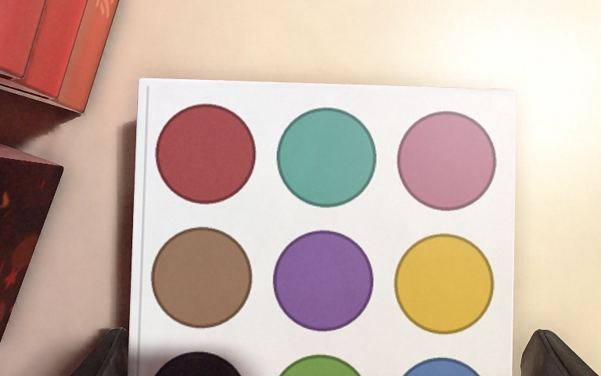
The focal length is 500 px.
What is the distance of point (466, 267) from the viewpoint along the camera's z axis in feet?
0.371

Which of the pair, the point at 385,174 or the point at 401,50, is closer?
the point at 385,174

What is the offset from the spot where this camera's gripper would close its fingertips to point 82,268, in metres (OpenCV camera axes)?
(-0.068, -0.016, 0.021)

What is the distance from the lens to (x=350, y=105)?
0.114 meters

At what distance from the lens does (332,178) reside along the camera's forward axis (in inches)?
4.46

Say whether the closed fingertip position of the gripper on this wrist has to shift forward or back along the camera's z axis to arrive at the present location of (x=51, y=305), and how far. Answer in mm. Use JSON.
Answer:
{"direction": "forward", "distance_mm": 21}

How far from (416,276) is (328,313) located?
0.022m

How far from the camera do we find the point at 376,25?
14.3 centimetres

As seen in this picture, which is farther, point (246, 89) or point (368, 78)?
point (368, 78)

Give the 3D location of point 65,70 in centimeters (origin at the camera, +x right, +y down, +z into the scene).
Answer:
(-5.7, -2.8, 12.0)

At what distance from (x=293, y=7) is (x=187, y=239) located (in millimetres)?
75

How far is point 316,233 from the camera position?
11.3 centimetres

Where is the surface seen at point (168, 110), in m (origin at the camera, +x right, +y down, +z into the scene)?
(-0.030, -0.018, 0.113)

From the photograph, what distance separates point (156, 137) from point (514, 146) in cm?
8.2

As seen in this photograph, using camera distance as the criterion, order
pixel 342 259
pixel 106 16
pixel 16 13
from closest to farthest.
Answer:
pixel 16 13 → pixel 342 259 → pixel 106 16

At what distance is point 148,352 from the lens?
112mm

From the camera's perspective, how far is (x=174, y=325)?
11.2cm

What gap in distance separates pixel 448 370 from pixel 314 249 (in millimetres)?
41

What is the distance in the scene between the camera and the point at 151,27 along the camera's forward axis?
0.468 ft

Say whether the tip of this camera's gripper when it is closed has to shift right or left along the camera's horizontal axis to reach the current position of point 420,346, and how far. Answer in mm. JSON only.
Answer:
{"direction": "right", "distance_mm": 21}

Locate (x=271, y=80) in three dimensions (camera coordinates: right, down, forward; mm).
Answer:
(-8, -31, 143)

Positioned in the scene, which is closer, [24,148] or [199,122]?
[199,122]

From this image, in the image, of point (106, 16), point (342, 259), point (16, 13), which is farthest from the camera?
point (106, 16)

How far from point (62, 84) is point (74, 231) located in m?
0.042

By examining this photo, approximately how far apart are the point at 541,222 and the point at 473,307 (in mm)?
46

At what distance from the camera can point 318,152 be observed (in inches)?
4.46

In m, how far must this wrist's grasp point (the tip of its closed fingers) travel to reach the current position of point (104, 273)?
0.067
